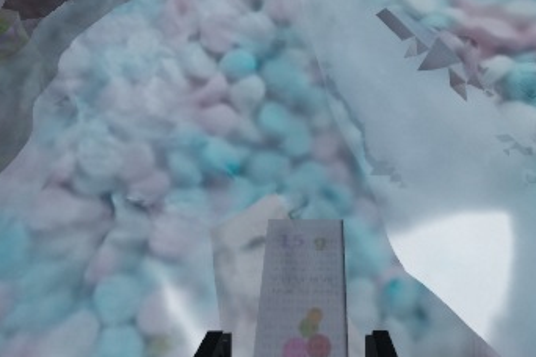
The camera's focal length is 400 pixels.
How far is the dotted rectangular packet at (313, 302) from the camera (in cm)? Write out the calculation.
Physical span ≈ 4.5 cm
Endpoints: (258, 302), (345, 302)
Apparent span = 345 − 258 = 87 px
Depth = focal length × physical span ÷ apparent span = 400 × 4.5 ÷ 87 = 20.7 cm
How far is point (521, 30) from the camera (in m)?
0.30
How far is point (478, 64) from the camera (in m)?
0.29
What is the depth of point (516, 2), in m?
0.30
